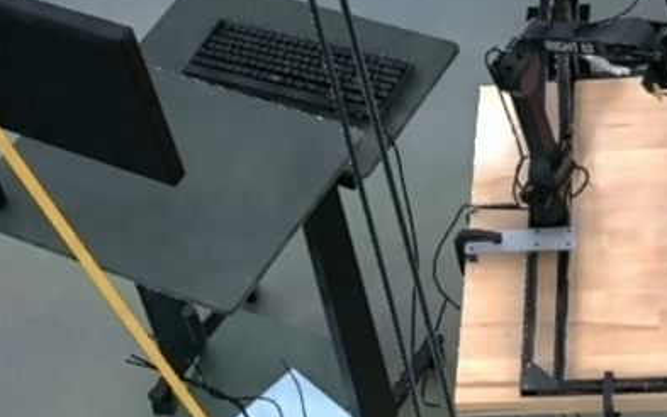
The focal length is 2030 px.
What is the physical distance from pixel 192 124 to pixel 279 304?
1.039m

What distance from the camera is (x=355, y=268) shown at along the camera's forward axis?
3882 mm

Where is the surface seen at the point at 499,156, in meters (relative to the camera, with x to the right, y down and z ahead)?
(0.305, -0.095, 3.714)

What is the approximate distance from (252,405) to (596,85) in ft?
3.619

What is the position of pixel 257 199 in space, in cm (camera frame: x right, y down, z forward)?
(-13.4, -1.6, 356.8)

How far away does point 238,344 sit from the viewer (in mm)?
4497

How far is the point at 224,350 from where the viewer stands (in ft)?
14.745

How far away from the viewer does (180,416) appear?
4393mm

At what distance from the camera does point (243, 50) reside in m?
3.930

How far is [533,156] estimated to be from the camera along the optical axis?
3424mm

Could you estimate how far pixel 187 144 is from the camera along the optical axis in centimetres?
369.5

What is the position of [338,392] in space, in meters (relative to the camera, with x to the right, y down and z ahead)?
(0.011, 0.396, 4.351)

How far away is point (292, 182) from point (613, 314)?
24.12 inches

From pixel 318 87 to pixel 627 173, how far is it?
2.006 feet

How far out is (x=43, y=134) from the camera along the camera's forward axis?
3.491 metres

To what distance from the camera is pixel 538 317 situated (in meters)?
3.442

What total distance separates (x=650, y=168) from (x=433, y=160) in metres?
1.321

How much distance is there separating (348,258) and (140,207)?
450 mm
